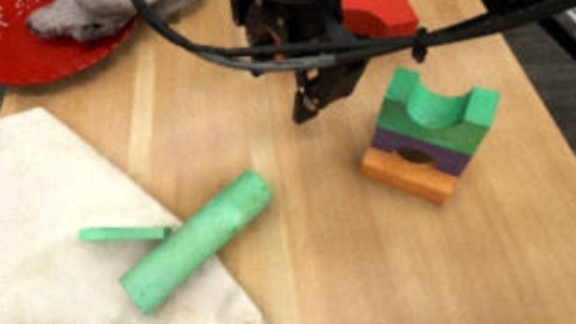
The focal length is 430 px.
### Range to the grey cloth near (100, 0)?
0.463 meters, roughly.

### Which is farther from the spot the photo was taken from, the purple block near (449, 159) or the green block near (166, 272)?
It would be the purple block.

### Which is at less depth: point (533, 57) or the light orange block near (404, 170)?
Going with the light orange block near (404, 170).

